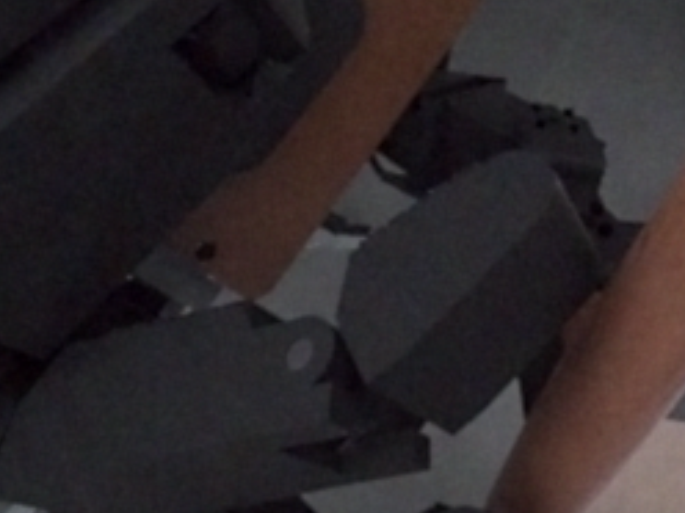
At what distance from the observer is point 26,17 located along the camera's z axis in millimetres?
87

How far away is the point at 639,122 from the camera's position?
1483 millimetres

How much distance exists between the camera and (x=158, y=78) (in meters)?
0.091

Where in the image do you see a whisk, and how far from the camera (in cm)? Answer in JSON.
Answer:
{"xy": [586, 448], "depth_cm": 9.1}

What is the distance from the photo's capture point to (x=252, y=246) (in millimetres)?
172

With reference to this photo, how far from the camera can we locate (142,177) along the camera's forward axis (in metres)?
0.096

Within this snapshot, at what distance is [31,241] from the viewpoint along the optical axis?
0.093 metres

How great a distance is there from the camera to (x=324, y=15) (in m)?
0.157

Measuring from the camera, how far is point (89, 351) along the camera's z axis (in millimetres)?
105
